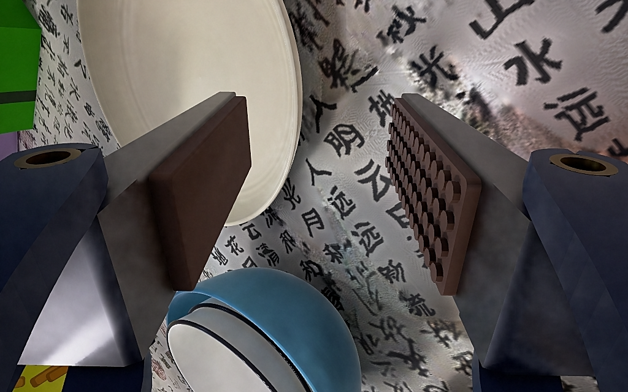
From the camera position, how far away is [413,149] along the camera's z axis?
7.4 cm

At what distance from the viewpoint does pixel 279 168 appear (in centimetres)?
21.5

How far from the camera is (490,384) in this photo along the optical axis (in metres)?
0.04

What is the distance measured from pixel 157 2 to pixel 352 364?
255 mm

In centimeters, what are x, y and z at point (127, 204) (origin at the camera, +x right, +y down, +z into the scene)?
(-2.2, 0.1, 4.3)

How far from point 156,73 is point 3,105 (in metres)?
0.27

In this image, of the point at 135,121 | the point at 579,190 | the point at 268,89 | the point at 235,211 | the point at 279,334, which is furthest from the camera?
the point at 135,121

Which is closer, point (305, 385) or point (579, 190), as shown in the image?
point (579, 190)

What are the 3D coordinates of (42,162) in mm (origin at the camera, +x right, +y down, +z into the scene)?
(-30, -4, 40)

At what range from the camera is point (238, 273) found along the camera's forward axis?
0.744ft

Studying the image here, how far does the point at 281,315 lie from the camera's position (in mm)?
192

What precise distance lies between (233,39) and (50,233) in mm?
204

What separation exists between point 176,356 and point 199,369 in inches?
0.89

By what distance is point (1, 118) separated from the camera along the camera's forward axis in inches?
16.22

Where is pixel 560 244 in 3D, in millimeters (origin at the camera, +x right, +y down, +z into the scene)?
(19, 4, 28)

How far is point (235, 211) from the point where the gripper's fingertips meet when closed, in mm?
156

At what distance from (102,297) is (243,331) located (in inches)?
6.61

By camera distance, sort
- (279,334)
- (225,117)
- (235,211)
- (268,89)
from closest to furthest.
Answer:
1. (225,117)
2. (279,334)
3. (268,89)
4. (235,211)

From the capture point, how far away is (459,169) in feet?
0.16

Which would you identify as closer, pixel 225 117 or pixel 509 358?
pixel 509 358

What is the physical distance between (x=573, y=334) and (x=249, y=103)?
0.20m

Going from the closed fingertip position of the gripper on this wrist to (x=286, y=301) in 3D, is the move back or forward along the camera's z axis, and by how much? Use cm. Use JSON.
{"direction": "forward", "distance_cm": 10.4}

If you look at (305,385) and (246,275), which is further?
(246,275)

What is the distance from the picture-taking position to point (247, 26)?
0.20 meters

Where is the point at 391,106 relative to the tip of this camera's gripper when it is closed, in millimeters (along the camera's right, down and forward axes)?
(19, -6, -6)

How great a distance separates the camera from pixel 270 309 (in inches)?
7.62

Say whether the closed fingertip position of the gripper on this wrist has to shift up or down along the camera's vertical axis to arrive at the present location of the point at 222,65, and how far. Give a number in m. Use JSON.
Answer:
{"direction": "up", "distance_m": 0.063}
